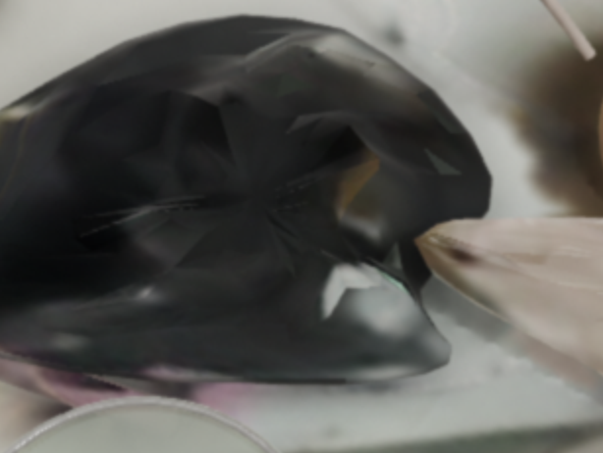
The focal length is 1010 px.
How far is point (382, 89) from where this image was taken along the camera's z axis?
0.789ft

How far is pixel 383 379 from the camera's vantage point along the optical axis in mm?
221

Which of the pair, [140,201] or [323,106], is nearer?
[140,201]

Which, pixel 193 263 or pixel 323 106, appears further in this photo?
pixel 323 106

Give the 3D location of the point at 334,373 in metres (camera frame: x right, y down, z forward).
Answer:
(0.007, 0.032, 0.218)

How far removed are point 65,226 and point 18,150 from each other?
0.072 feet

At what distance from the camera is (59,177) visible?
0.217 metres

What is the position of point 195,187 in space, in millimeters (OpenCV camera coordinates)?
(-23, -8, 216)

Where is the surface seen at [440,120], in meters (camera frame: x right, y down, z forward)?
(0.033, -0.025, 0.239)

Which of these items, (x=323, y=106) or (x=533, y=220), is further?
(x=323, y=106)

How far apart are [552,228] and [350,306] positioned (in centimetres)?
4.5

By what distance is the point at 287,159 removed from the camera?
22.3 centimetres

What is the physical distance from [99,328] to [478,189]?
93 millimetres

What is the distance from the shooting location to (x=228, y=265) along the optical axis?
215mm

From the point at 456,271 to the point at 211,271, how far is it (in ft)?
0.168

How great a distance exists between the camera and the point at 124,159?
0.222 meters

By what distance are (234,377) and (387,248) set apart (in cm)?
4.4

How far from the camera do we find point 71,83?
231 mm

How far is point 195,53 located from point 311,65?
0.091ft

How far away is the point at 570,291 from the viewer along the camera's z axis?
19.9cm

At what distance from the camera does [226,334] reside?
21.2cm
